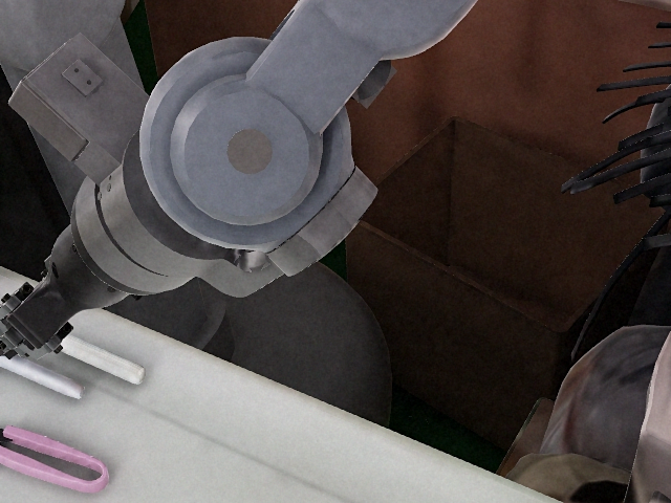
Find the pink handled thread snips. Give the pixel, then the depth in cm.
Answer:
(15, 434), 78.7 cm

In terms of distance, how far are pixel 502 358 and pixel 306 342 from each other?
0.252 m

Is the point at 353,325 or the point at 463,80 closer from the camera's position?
the point at 353,325

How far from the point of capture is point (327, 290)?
5.098 feet

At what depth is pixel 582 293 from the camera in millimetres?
1806

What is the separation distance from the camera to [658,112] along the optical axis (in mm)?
1104

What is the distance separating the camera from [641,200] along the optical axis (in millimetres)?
1652

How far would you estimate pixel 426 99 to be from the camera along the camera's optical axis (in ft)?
5.906

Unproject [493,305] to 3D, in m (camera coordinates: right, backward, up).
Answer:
(0.183, -1.535, -0.063)

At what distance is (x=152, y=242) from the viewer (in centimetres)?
61.5

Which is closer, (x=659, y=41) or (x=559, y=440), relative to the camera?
(x=559, y=440)

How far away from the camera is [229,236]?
22.60 inches

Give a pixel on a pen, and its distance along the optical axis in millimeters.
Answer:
(37, 372), 821 millimeters

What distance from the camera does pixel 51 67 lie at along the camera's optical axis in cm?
62.0

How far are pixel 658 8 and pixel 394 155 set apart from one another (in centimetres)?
49.6

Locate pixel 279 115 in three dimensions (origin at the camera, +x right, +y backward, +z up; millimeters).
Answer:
(-23, -547, 56)

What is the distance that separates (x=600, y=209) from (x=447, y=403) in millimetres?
319

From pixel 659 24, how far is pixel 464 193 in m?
0.671

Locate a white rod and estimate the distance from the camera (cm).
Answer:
(90, 350), 83.1 cm

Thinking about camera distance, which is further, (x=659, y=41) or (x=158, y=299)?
(x=659, y=41)
